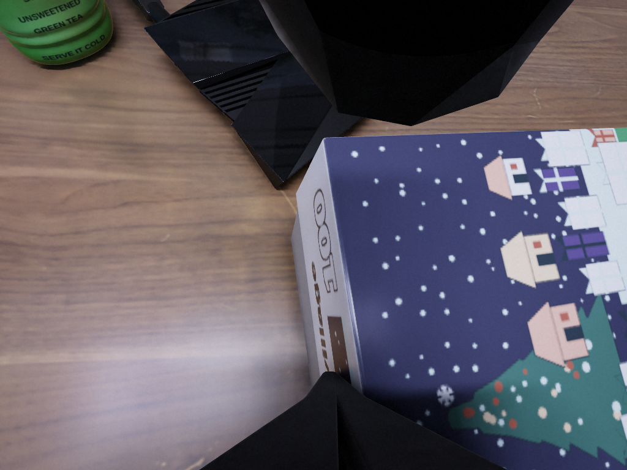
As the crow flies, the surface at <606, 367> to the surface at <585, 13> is 35 centimetres.
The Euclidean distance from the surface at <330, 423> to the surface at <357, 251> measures 5 centimetres.
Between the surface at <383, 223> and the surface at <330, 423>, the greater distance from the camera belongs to the surface at <383, 223>.
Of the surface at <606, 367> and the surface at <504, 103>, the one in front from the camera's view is the surface at <606, 367>.
